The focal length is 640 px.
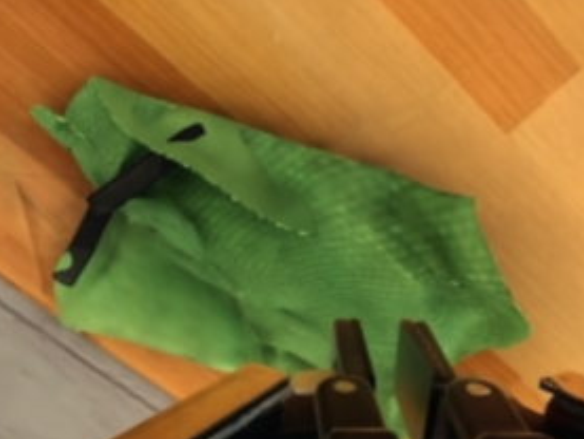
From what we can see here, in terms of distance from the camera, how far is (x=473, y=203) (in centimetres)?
19.8

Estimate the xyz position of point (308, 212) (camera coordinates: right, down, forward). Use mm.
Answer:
(5, -2, 205)

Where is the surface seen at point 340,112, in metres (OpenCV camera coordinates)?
(0.017, -0.036, 0.224)

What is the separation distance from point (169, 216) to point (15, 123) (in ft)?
0.228

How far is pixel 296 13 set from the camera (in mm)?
213

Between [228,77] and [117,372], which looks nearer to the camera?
[228,77]

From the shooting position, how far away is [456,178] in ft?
0.761

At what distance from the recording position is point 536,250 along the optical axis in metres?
0.242

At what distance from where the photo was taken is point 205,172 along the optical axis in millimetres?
199

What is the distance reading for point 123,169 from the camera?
8.13 inches

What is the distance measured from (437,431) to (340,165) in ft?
0.325

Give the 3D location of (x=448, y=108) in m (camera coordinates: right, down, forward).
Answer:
(0.053, -0.037, 0.223)

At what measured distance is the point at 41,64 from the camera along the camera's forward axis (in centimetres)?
22.0

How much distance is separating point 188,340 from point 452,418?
0.449 ft

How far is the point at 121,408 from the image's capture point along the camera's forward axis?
0.808 feet

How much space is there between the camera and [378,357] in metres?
0.209

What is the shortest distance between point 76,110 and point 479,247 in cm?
13.4

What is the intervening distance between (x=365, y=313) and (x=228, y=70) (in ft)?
0.304

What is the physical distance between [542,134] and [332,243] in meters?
0.085
